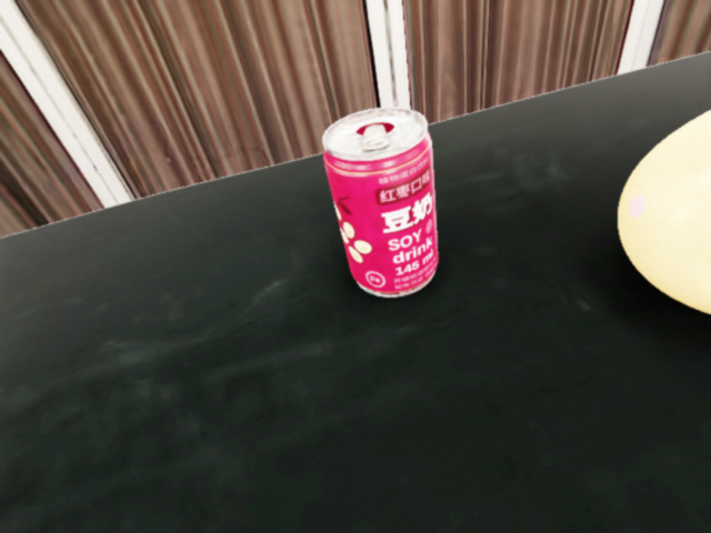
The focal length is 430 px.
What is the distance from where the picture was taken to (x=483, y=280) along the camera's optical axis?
9.33 inches

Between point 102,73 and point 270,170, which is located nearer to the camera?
point 270,170

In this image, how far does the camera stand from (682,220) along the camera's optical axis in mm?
167

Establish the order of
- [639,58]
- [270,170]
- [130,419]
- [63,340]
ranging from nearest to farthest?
[130,419]
[63,340]
[270,170]
[639,58]

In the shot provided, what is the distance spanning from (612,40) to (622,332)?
848 mm

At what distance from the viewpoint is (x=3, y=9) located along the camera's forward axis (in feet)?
1.82

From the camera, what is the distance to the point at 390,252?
0.703ft

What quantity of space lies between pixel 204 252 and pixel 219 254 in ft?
0.04

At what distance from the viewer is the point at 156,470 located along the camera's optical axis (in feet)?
0.61

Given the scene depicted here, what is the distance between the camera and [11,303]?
0.972 ft

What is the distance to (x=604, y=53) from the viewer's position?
0.82 m

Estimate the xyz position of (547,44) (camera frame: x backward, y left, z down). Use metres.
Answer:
(-0.758, -0.341, -0.394)

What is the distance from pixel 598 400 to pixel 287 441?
0.13m

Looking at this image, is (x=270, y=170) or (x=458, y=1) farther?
(x=458, y=1)

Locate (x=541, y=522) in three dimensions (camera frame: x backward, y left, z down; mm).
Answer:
(-149, -65, 89)

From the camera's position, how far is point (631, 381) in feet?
0.59

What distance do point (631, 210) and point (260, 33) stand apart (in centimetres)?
59.1
